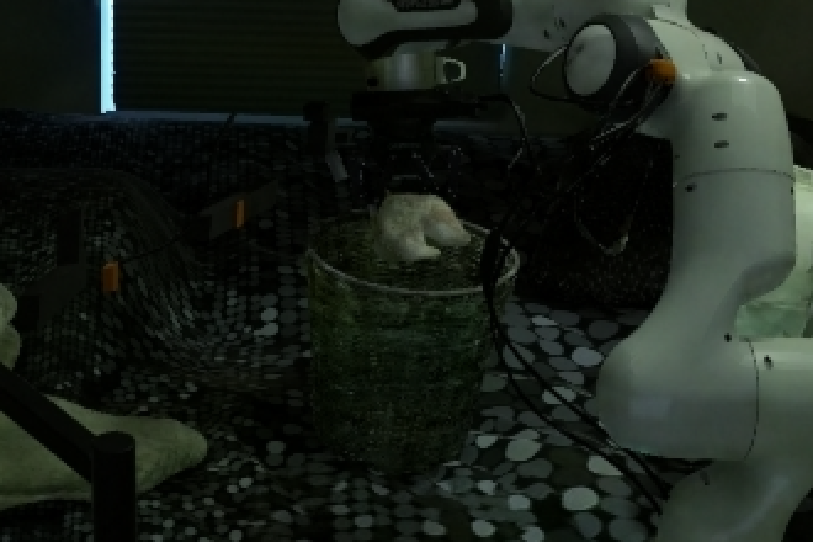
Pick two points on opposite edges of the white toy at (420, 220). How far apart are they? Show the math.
Physical span ≈ 7.9 cm
Endpoints: (416, 260), (423, 195)
Span in the image = √((423 − 416)² + (260 − 195)²) = 65 px
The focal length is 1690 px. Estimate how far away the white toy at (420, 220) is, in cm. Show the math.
Depth = focal length × physical span ÷ span in the image = 1690 × 7.9 ÷ 65 = 205.4 cm
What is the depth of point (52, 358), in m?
2.229
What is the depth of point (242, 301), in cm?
253.6
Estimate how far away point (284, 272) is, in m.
2.586
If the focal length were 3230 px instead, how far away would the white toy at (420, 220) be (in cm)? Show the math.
Depth = focal length × physical span ÷ span in the image = 3230 × 7.9 ÷ 65 = 392.6 cm
